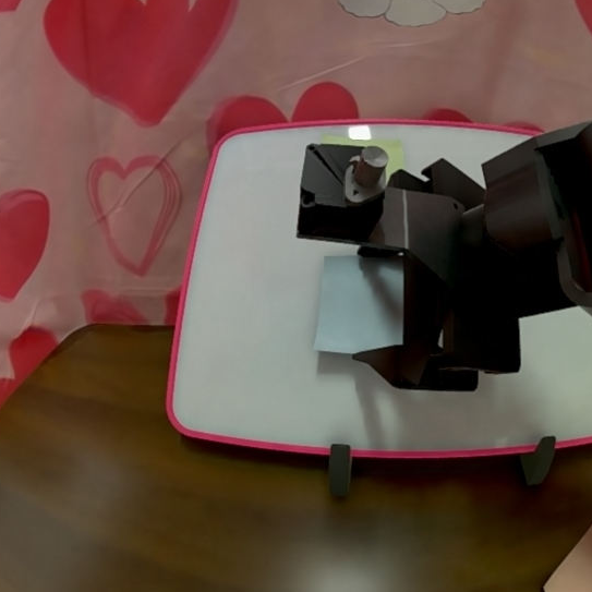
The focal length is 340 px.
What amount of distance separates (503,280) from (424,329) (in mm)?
40

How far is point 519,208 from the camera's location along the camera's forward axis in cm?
9.9

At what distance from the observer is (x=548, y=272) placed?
98 mm

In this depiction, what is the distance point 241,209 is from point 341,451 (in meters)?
0.214

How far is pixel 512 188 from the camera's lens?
0.343ft

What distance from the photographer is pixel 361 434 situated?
0.705 ft

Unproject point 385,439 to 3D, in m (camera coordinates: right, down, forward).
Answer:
(0.061, 0.099, 0.210)

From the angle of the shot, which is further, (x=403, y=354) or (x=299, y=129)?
(x=299, y=129)

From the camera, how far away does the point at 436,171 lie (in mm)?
145

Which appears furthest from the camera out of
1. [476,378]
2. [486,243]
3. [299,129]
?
[299,129]

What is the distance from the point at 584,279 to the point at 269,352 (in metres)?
0.205

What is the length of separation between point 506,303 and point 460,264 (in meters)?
0.026

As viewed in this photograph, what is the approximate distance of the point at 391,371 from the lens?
0.146m

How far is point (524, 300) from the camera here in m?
0.112

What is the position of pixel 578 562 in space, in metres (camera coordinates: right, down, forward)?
(0.181, 0.172, 0.110)

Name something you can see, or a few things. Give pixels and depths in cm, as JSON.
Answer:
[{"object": "dark grey whiteboard stand", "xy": [529, 459], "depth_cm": 18.3}]

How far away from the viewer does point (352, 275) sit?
0.793 feet

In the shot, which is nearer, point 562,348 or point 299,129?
point 562,348
